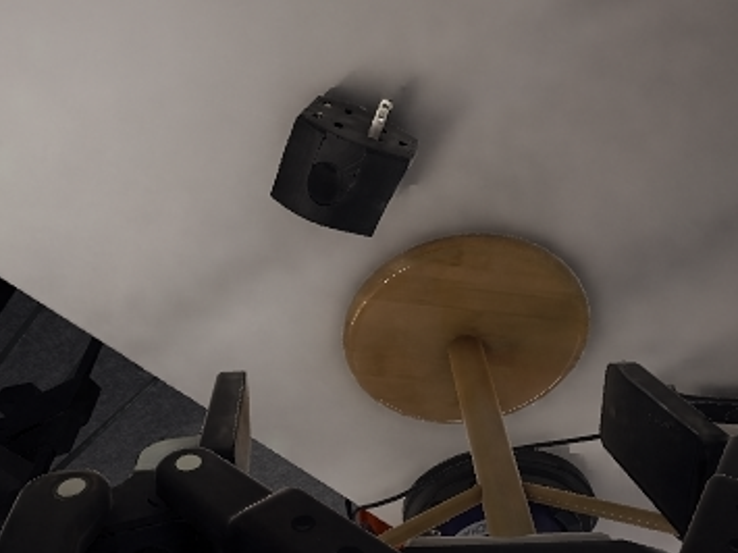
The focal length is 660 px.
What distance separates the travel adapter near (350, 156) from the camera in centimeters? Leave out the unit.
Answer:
32.7
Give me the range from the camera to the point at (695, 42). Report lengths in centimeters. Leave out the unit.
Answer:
35.8
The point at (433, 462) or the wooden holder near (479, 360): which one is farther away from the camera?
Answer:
point at (433, 462)
